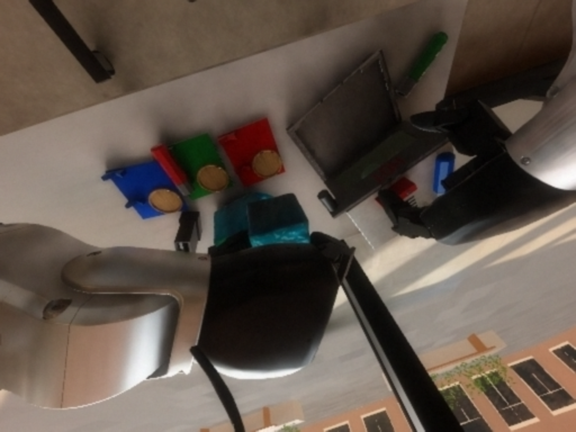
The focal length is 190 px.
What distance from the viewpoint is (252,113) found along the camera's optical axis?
27.7 centimetres

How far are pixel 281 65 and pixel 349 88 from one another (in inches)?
3.76

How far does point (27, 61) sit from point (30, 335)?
3.923 feet

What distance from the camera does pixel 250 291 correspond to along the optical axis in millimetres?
95

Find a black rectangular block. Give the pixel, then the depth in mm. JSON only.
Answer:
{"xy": [188, 239], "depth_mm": 297}

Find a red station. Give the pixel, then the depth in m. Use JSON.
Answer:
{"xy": [258, 150], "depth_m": 0.305}

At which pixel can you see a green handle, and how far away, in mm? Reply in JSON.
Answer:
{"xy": [404, 87], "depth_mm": 284}

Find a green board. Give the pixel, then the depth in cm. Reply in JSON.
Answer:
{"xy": [206, 179], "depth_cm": 31.5}

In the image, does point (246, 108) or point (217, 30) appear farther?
point (217, 30)

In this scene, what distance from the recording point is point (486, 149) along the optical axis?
0.140 metres

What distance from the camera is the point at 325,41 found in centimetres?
24.5

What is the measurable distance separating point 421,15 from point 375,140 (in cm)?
15.5

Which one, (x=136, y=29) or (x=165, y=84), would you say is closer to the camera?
(x=165, y=84)

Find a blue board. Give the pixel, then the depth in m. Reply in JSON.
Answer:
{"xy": [149, 185], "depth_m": 0.301}

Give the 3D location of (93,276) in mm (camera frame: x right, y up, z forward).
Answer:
(-75, -23, 74)

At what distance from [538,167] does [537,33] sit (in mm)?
1715

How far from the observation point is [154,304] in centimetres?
7.8

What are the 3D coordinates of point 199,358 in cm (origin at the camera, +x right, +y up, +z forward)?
(-3.9, -6.3, 8.4)

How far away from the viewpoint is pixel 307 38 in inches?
9.44

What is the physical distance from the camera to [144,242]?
0.371 m

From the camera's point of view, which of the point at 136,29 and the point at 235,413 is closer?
the point at 235,413

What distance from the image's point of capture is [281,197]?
21.7cm
